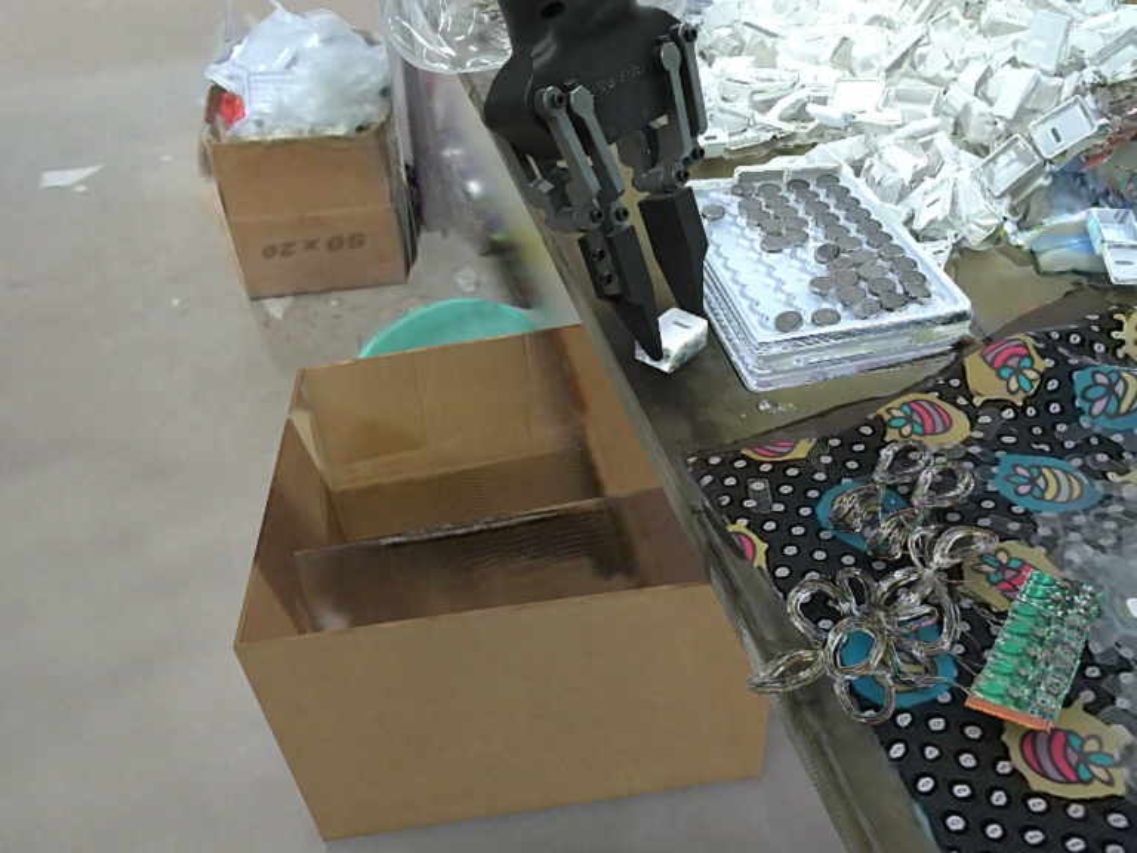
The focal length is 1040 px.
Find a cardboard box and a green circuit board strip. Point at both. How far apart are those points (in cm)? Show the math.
Cardboard box: pixel (302, 239), depth: about 175.8 cm
Green circuit board strip: pixel (1023, 670), depth: about 30.2 cm
Gap in the image plane: about 70.0 cm
Depth gap = 175.8 - 30.2 = 145.6 cm
Straight-line distance = sqrt(gap in the image plane^2 + depth gap^2) = sqrt(70.0^2 + 145.6^2) = 161.6 cm
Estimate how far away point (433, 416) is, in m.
1.180
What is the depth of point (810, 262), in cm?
45.6
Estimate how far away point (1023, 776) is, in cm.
28.5
